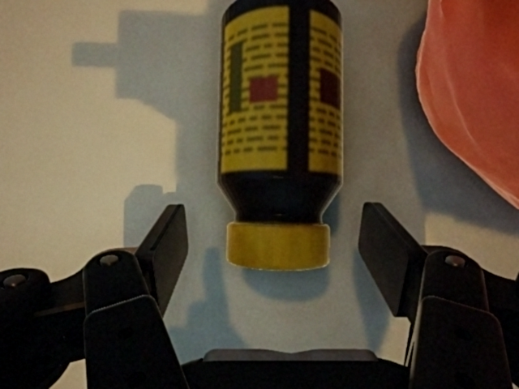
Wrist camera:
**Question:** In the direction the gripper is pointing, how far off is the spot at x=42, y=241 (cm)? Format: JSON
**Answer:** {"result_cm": 2}

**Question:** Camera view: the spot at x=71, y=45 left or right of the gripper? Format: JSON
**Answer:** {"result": "left"}

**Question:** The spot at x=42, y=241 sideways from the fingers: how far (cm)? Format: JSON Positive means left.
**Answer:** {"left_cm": 11}

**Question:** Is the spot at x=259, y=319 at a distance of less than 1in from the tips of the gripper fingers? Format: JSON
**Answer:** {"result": false}

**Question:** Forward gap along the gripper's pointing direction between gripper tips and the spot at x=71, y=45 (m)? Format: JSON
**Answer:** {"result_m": 0.06}

